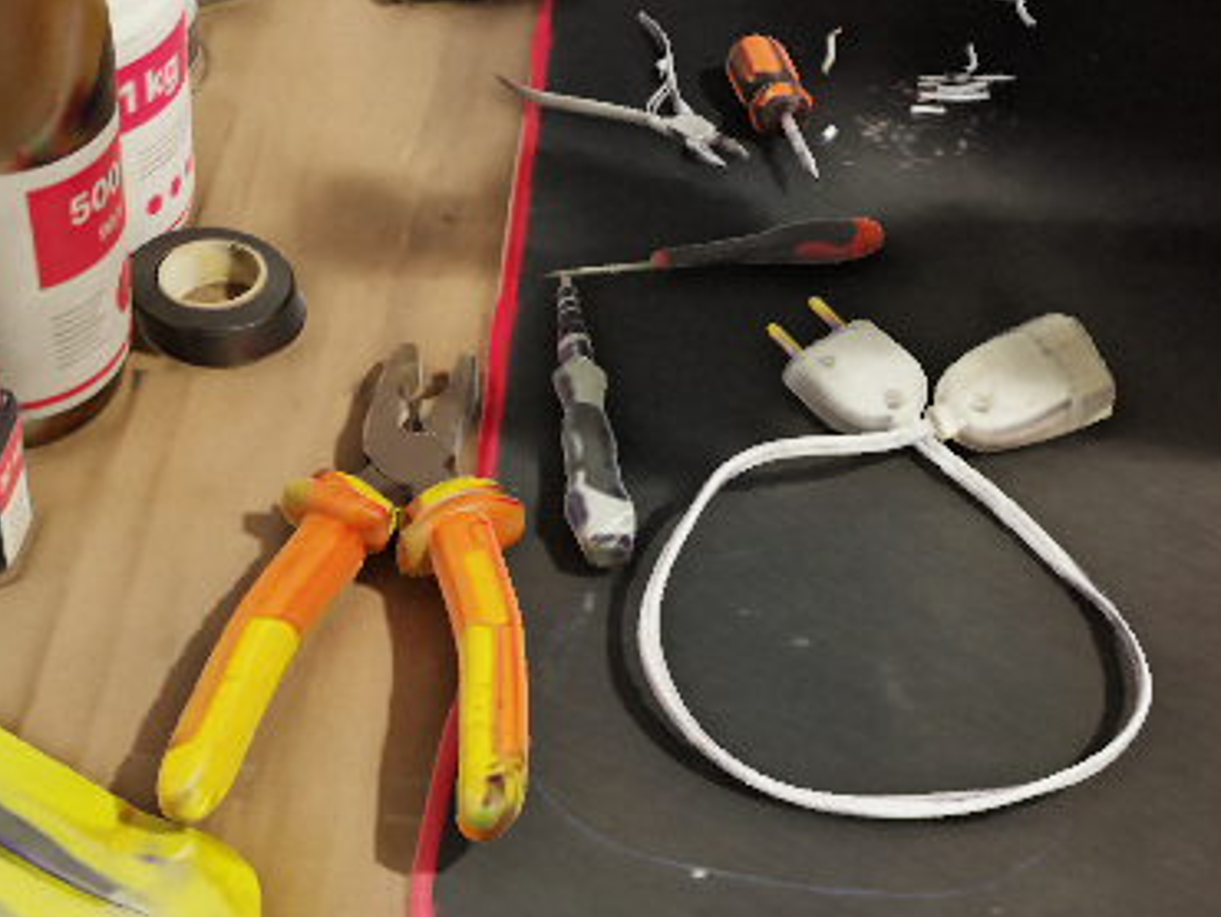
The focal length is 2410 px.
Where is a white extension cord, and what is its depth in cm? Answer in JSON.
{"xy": [866, 367], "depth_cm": 79.7}
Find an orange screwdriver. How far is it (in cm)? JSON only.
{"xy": [783, 113], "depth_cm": 90.5}
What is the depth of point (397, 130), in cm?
91.2
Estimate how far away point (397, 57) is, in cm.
94.7
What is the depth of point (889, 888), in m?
0.662
